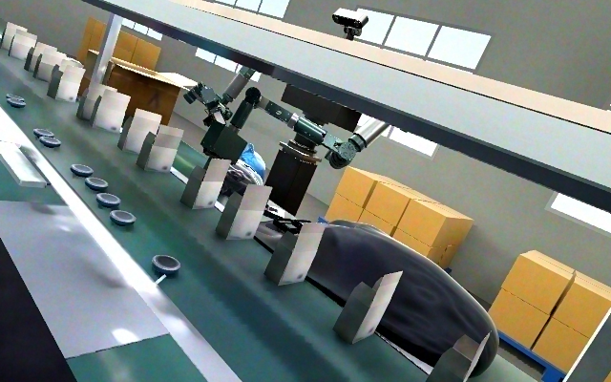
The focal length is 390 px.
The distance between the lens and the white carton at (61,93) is 168.7 cm.
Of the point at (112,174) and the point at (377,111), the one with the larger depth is the point at (112,174).
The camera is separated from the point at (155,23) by 140.3 cm.
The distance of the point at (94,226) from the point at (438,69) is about 72.4 cm.
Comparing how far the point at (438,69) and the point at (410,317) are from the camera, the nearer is the point at (438,69).
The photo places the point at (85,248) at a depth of 70.9 cm.
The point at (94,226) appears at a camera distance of 79.9 cm.
